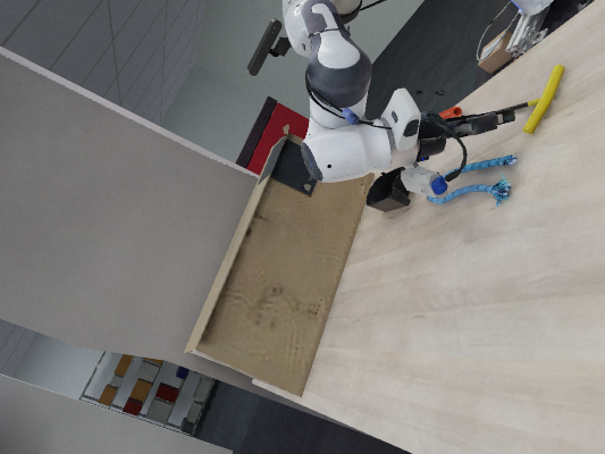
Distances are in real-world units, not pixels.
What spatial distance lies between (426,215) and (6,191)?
1519 millimetres

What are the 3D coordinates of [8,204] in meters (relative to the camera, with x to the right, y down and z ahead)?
(-1.087, -0.082, 1.560)

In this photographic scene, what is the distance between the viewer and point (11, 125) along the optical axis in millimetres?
1629

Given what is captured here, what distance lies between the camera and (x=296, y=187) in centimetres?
131.6

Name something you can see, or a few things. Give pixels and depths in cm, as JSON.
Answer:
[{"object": "brown cardboard box", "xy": [275, 252], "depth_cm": 123.8}, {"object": "blue rope", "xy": [497, 188], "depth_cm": 73.2}, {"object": "small carton", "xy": [492, 64], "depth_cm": 123.9}]

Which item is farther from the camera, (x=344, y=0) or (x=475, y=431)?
(x=344, y=0)

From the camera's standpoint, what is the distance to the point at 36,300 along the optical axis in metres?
1.518

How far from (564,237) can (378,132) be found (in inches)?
12.14

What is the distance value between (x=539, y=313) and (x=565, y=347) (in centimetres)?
6.3

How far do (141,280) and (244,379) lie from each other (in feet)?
1.873

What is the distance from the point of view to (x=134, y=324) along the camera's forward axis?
5.264 feet

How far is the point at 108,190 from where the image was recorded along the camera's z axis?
169.0cm

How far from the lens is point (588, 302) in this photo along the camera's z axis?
0.494 meters

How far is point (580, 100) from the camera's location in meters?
0.660

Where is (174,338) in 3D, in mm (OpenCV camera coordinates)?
(-501, 437, 1639)

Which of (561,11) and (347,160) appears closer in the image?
(347,160)

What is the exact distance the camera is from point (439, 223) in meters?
0.893

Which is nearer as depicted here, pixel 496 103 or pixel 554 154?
pixel 554 154
